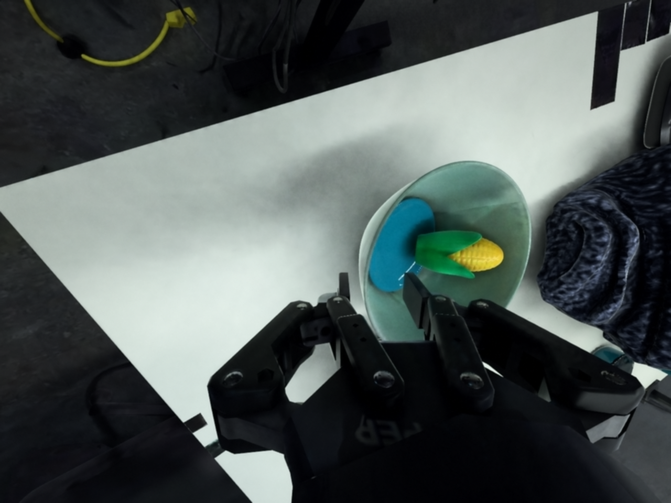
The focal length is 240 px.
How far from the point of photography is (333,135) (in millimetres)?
222

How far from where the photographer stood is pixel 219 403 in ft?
0.244

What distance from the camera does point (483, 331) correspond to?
0.380 ft

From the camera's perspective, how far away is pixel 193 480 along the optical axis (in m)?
0.619

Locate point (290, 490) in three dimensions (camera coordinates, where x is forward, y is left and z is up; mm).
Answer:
(321, 60, -317)

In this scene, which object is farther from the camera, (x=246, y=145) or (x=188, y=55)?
(x=188, y=55)

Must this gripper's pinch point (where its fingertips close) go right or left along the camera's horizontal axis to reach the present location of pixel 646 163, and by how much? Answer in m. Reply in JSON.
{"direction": "right", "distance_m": 0.366}

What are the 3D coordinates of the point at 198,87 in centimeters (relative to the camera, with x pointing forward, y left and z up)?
(78.8, 44.5, 53.4)

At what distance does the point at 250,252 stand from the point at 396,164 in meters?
0.170

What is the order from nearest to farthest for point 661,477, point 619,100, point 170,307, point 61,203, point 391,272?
point 61,203 → point 170,307 → point 391,272 → point 619,100 → point 661,477

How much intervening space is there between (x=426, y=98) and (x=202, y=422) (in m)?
0.405

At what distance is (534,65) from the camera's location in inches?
10.77

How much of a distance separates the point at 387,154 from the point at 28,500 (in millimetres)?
997

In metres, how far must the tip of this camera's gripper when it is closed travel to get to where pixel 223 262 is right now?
0.138

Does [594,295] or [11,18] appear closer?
[594,295]

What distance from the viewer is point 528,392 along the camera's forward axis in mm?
76

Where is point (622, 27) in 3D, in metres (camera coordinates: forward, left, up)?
(0.301, -0.358, 0.279)

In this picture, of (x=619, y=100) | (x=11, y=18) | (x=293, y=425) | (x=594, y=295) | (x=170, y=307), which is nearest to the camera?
(x=293, y=425)

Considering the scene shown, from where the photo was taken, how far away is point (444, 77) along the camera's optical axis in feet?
0.794

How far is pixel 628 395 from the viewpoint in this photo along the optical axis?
7.1 centimetres

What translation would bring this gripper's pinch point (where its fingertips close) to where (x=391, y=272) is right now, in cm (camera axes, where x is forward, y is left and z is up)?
(8.6, -3.2, 0.1)

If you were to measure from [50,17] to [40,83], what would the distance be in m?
0.171

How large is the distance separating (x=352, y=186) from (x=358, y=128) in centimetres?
5.4

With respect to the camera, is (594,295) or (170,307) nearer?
(170,307)

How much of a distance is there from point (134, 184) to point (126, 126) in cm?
83.2

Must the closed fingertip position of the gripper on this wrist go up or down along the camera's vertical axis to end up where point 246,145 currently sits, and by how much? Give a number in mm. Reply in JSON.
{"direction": "up", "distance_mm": 111}

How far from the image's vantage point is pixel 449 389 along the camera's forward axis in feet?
0.235
